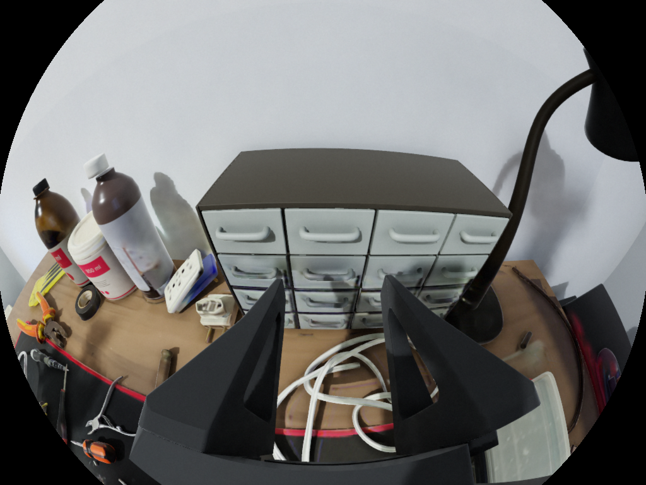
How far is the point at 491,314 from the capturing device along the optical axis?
8.35 inches

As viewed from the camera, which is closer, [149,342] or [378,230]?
[378,230]

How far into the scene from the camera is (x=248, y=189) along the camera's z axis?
137 millimetres

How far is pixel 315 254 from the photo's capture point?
15.0 centimetres

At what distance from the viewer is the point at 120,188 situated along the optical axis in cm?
15.8

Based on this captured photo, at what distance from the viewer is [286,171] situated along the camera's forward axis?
156 millimetres

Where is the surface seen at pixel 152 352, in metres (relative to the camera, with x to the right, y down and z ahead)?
(-0.200, 0.129, 0.188)

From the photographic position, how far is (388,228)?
134 mm

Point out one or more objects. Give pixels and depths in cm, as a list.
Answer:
- bottle (113, 220): 15.8 cm
- coiled white cable (317, 373): 17.6 cm
- white plug adapter (221, 312): 20.6 cm
- white multi-socket outlet (192, 282): 22.3 cm

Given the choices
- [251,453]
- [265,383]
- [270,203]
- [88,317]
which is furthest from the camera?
[88,317]

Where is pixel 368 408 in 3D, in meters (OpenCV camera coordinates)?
(0.042, 0.152, 0.165)

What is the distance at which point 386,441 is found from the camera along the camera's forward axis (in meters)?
0.138

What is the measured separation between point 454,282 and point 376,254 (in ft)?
0.289

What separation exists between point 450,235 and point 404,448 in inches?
5.10

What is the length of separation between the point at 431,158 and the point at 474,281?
13.9cm

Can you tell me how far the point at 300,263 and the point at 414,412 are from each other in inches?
4.58

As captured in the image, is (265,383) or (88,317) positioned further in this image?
(88,317)

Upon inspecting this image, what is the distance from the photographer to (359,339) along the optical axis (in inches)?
8.30
